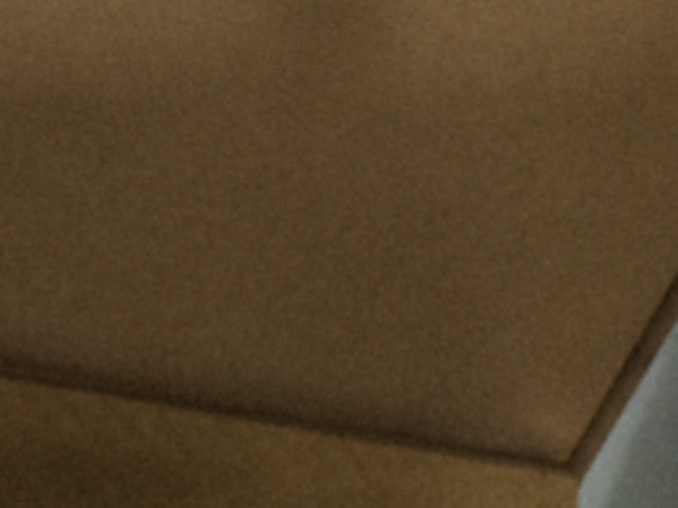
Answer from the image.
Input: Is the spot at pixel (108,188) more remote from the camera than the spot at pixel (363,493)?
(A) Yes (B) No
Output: B
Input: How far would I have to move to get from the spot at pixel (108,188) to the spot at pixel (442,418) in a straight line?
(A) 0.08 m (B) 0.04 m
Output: A
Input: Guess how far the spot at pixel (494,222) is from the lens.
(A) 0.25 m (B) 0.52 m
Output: A
